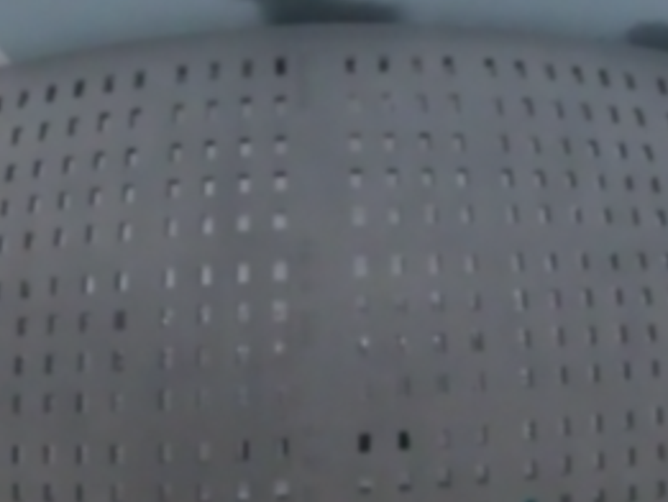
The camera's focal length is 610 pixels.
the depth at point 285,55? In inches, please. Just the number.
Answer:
3.6
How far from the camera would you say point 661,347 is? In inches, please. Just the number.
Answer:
3.1
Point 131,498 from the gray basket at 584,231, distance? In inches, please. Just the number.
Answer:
2.9
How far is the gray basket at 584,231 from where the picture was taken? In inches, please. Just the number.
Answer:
3.3
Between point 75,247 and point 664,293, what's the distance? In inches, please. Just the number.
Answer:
3.4
